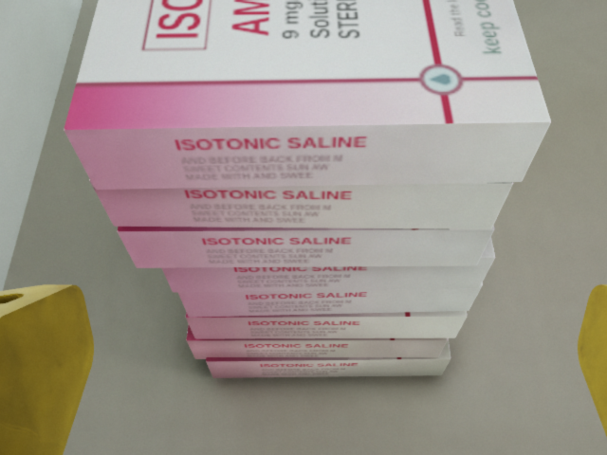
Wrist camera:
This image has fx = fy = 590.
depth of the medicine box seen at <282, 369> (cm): 28
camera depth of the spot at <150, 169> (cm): 15
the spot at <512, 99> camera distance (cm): 14
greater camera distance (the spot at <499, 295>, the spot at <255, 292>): spot at <499, 295>
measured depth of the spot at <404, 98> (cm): 14
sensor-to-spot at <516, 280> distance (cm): 32
